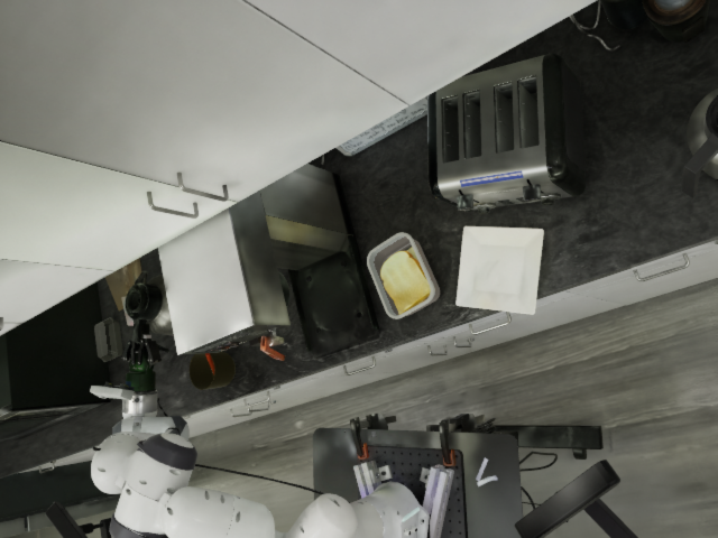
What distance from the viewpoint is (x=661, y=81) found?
1215mm

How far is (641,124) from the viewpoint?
1.228 metres

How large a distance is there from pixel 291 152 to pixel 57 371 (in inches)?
52.70

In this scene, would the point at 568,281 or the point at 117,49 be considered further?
the point at 568,281

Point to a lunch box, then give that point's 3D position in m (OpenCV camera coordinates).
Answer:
(375, 265), at (0.040, -0.010, 1.507)

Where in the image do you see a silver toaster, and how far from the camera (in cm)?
(523, 148), 116.4 cm

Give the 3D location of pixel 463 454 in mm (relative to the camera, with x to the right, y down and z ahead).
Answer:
(254, 449, 1499)

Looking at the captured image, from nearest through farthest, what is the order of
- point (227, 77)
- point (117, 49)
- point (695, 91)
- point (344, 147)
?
point (117, 49) → point (227, 77) → point (695, 91) → point (344, 147)

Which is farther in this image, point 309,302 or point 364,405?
point 364,405

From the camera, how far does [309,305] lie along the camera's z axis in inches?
64.70

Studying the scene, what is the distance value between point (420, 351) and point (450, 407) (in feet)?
1.976

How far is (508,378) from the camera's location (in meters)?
2.216

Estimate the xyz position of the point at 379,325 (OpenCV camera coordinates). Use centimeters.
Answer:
(5.1, 13.9, 152.5)

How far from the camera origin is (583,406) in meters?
2.062

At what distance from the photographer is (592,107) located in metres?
1.285

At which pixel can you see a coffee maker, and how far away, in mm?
(313, 219), 1454 mm

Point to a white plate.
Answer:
(491, 262)

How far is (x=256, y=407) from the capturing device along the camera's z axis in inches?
90.00

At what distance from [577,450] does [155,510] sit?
4.629 feet

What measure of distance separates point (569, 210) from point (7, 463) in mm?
2316

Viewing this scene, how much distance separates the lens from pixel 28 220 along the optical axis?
3.503 ft
